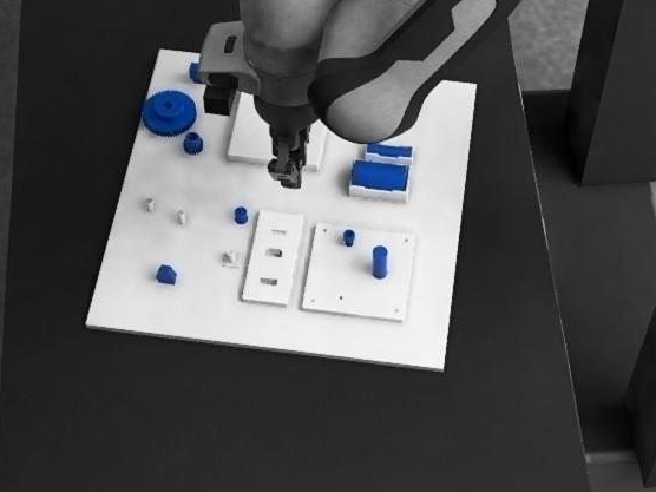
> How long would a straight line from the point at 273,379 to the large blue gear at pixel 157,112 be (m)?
0.36 m
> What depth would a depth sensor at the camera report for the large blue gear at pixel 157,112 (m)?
1.74 m
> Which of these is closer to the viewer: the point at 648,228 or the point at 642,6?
the point at 642,6
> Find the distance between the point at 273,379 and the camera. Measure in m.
1.58 m
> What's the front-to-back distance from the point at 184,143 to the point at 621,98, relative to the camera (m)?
0.40 m
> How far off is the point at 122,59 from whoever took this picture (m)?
1.82 m
